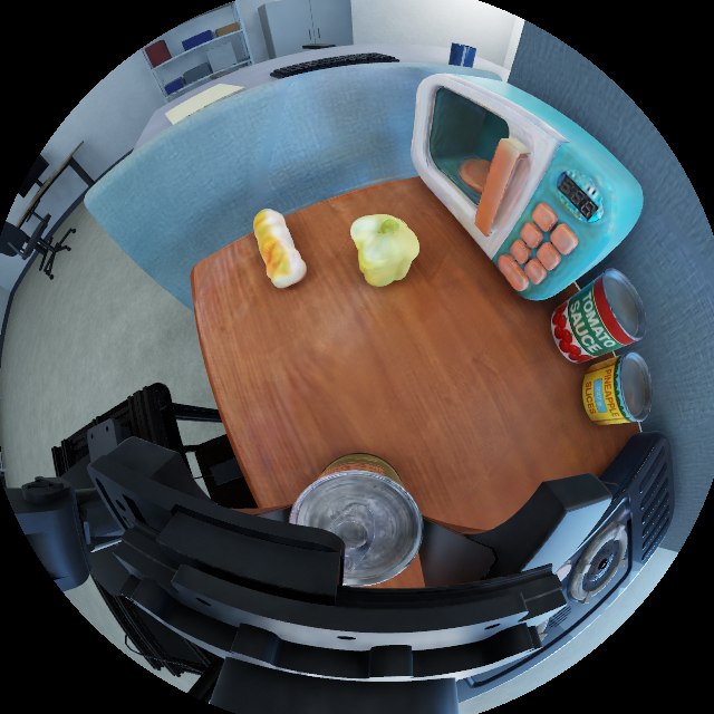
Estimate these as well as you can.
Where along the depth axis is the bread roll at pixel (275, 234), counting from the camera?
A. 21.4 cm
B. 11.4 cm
A.
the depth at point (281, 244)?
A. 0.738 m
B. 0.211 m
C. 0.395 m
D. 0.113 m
B.
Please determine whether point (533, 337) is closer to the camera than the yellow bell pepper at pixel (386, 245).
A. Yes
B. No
B.
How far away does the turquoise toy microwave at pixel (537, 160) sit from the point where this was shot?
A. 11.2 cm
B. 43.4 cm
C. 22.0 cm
A.
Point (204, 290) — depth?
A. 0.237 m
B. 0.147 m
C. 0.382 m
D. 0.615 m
A.
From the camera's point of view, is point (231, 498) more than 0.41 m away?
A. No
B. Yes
B.
